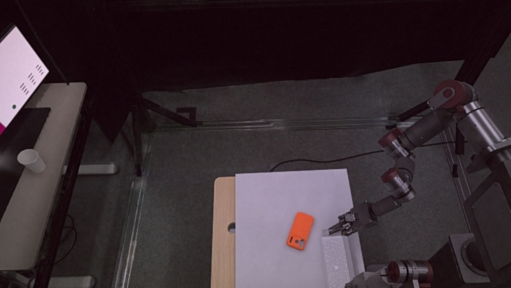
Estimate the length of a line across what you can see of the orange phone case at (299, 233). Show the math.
Real span ~ 15.4 cm
Endpoints: (294, 248), (306, 214)
Apparent span = sqrt((306 - 294)**2 + (248 - 214)**2) = 36 px
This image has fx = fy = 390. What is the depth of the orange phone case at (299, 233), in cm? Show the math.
Depth = focal length * real span / apparent span = 390 * 15.4 / 36 = 166.8 cm
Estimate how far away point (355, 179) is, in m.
2.46
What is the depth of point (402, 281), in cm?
108.4
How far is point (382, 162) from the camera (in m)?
2.51
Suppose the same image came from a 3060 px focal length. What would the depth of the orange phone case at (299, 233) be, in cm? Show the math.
Depth = focal length * real span / apparent span = 3060 * 15.4 / 36 = 1309.0 cm
